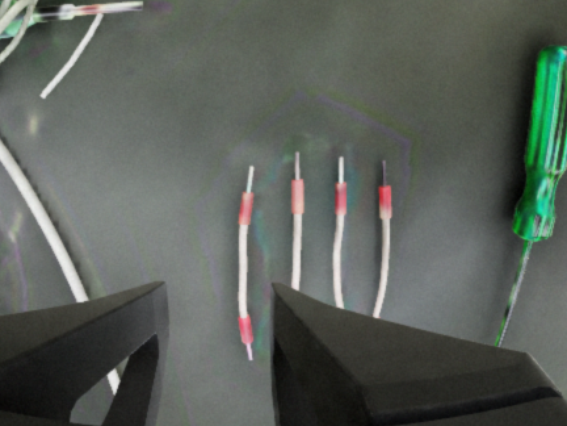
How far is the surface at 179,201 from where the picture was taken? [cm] 14.9 cm.
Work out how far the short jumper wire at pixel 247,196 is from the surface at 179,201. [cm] 2.3 cm.
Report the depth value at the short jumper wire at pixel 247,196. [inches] 5.8 in.
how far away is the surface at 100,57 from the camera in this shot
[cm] 13.2 cm.
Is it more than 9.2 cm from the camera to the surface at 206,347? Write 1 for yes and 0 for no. 1
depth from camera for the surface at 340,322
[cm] 6.2 cm.
